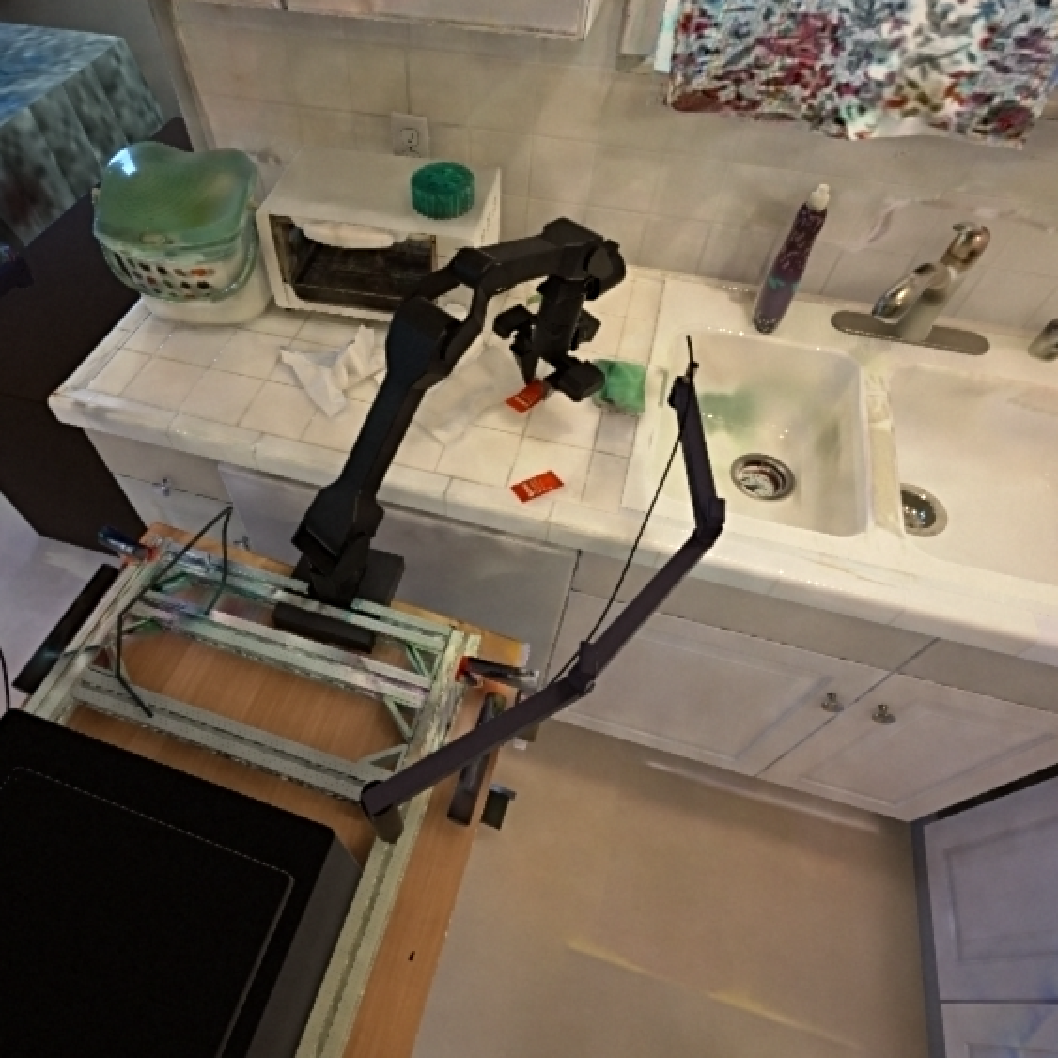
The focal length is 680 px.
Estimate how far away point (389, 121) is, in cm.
121.9
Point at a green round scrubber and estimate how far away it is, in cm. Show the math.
Position in the image: (450, 192)
Edge pixels: (411, 190), (474, 190)
Span in pixels = 474 − 411 = 63 px
Actual span ≈ 9.8 cm
Distance from the camera = focal length × actual span ÷ span in pixels = 680 × 9.8 ÷ 63 = 105.8 cm
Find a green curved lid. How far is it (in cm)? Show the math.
Position in the image: (160, 232)
Edge pixels: (101, 245), (257, 225)
Span in pixels = √((257 − 101)² + (245 − 225)²) = 157 px
Actual span ≈ 24.9 cm
Distance from the camera = focal length × actual span ÷ span in pixels = 680 × 24.9 ÷ 157 = 107.8 cm
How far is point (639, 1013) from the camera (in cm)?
137.0
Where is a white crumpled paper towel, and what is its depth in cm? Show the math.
Position in the image: (354, 359)
Edge pixels: (302, 383), (373, 329)
Span in pixels = √((373 − 302)² + (383 − 329)²) = 89 px
Actual span ≈ 15.2 cm
Distance from the camera = focal length × actual span ÷ span in pixels = 680 × 15.2 ÷ 89 = 116.1 cm
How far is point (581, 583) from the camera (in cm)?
110.1
